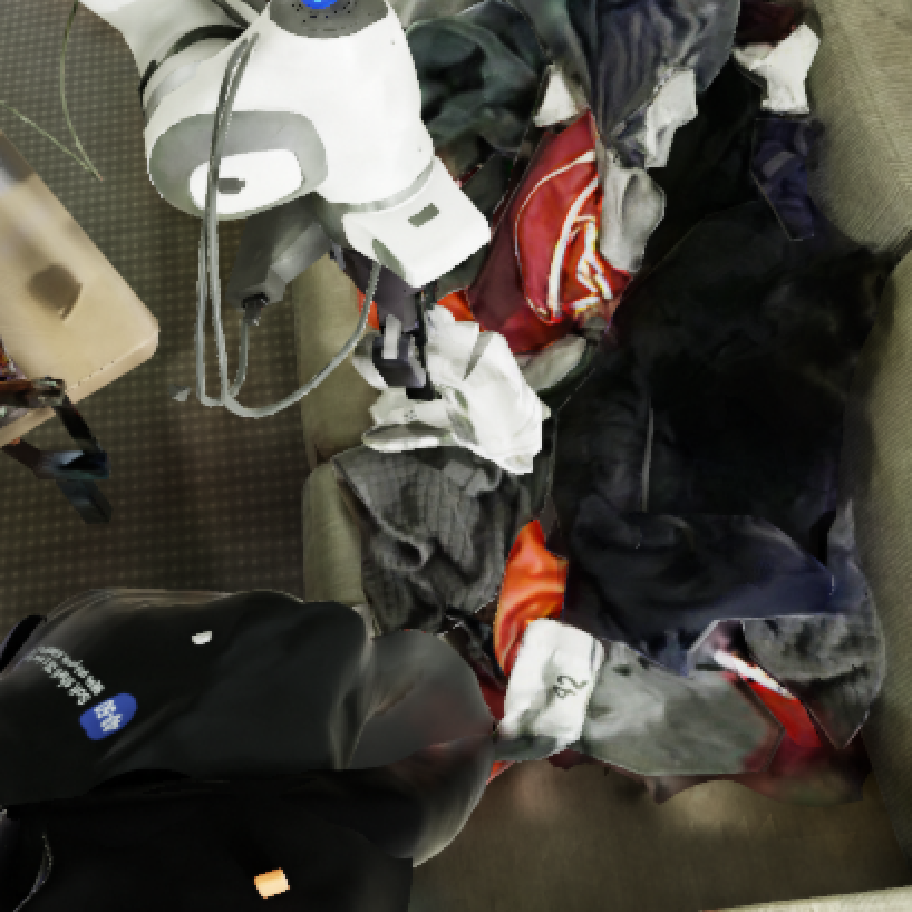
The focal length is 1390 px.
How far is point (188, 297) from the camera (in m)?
2.415
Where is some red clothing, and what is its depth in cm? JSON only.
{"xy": [540, 277], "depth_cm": 155.2}
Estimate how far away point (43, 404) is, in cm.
121.8
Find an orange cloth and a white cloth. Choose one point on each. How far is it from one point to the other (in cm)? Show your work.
Orange cloth: pixel (538, 598), depth ≈ 137.8 cm
White cloth: pixel (556, 685), depth ≈ 133.8 cm
Difference across the image ≈ 7.5 cm
Depth difference = 137.8 - 133.8 = 4.0 cm
Straight-line distance = sqrt(difference across the image^2 + depth difference^2) = sqrt(7.5^2 + 4.0^2) = 8.5 cm
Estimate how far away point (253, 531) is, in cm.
211.4
